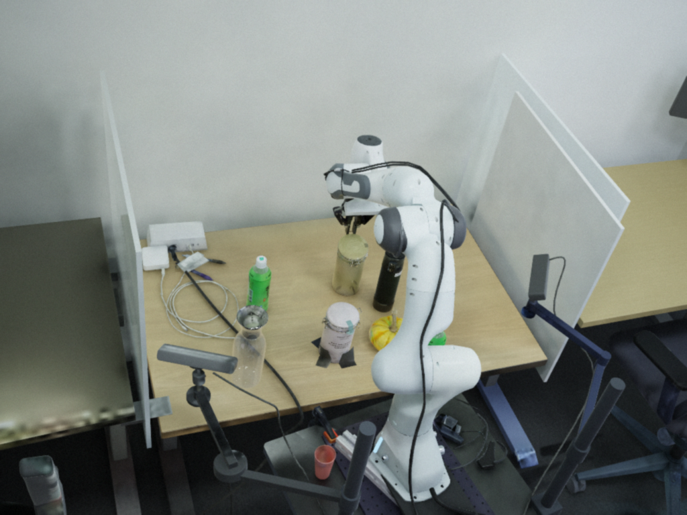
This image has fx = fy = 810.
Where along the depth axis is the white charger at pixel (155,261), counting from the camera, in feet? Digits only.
8.2
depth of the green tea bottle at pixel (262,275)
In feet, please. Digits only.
7.6
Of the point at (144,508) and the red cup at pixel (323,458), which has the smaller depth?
red cup at pixel (323,458)
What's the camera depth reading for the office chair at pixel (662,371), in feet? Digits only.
8.2
